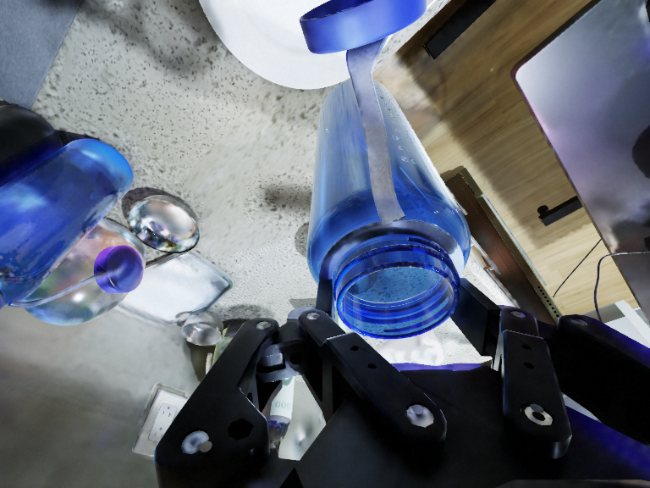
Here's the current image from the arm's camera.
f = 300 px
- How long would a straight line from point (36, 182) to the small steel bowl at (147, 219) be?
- 18.7 centimetres.
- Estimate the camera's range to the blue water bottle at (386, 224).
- 13.9 centimetres.
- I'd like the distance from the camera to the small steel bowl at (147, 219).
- 52.2 centimetres.
